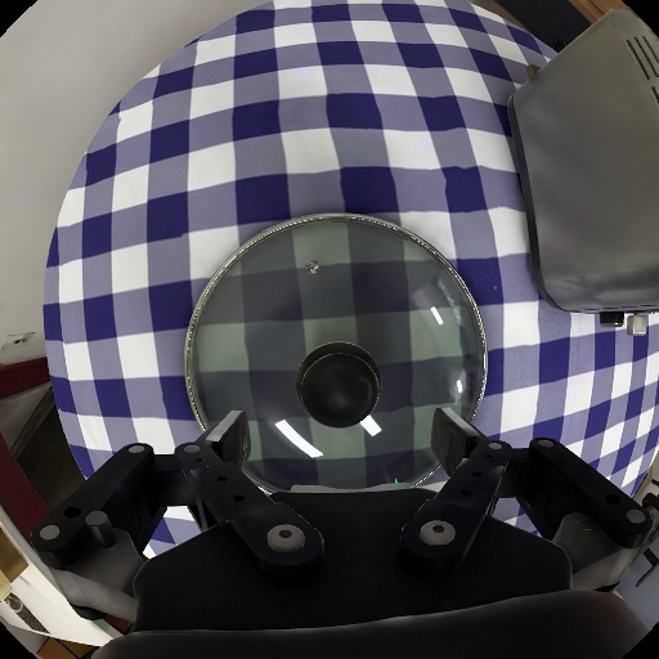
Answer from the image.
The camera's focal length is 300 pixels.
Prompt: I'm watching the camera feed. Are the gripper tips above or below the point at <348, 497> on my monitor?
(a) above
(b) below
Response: a

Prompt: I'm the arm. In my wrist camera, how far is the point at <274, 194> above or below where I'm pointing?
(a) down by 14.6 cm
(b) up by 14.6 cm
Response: b

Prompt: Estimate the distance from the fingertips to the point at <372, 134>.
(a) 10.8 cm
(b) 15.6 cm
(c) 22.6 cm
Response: c

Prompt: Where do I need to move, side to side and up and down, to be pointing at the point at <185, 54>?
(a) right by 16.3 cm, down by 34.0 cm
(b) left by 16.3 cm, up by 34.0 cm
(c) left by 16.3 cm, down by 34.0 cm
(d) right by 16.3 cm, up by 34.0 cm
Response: b

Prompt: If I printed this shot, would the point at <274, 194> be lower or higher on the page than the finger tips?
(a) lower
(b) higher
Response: b

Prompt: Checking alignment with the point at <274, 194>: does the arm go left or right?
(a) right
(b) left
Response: b

